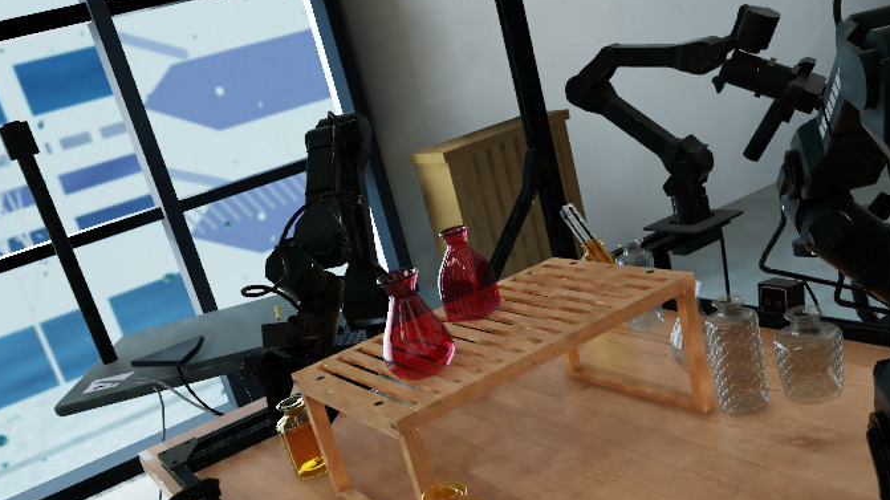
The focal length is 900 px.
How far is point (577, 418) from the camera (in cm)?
112.6
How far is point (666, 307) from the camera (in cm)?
139.5
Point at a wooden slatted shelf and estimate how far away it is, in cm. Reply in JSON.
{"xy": [370, 405], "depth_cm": 88.1}
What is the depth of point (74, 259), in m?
2.016
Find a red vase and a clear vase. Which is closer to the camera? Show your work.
Red vase: pixel (413, 321), depth ≈ 88.4 cm
Clear vase: pixel (732, 349), depth ≈ 98.7 cm
Compare the depths: 88.4 < 98.7
Answer: red vase
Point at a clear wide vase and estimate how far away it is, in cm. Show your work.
Location: (819, 364)
Endpoints: (809, 305), (809, 404)
Size in the image = 404 - 305 = 99 px
Actual size ≈ 11.0 cm
Depth = focal length · actual size / size in the image = 900 · 11.0 / 99 = 100.0 cm
